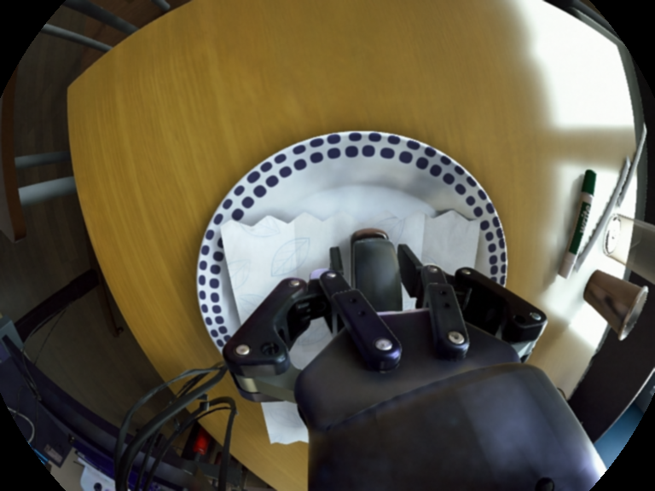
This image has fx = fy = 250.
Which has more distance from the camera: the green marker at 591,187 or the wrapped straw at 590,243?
wrapped straw
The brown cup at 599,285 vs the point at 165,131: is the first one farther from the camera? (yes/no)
yes
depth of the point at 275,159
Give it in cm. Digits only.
14.6
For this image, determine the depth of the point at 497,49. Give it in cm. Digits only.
12.8
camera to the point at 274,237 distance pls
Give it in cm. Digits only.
16.9
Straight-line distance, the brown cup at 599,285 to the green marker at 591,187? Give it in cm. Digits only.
14.4
